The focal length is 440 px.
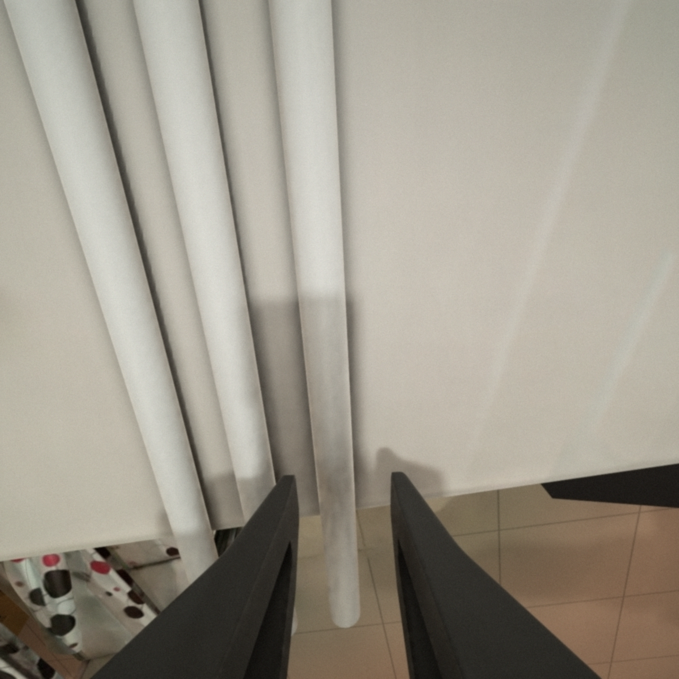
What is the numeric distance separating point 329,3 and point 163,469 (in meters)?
0.11

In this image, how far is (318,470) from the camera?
122mm

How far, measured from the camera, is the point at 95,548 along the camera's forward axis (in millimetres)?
674

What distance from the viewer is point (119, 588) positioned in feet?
2.35

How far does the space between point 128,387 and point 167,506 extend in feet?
0.13

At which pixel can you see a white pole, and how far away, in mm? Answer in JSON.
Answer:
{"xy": [63, 98], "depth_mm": 78}

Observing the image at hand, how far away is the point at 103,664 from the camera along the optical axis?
30.78 inches

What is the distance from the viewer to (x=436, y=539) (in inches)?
2.96

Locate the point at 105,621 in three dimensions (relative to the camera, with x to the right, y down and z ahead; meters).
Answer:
(-0.403, 0.486, 0.753)

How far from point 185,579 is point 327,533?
0.92 m

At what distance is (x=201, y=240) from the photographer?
90mm

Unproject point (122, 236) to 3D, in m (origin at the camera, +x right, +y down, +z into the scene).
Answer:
(-0.045, -0.022, 0.092)

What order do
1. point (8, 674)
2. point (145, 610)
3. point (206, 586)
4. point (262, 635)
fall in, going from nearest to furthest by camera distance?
point (206, 586), point (262, 635), point (8, 674), point (145, 610)

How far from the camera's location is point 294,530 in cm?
10.2

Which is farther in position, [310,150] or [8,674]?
[8,674]

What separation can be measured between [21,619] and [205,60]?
1598 mm

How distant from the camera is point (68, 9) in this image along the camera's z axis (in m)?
0.07

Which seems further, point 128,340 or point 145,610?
point 145,610
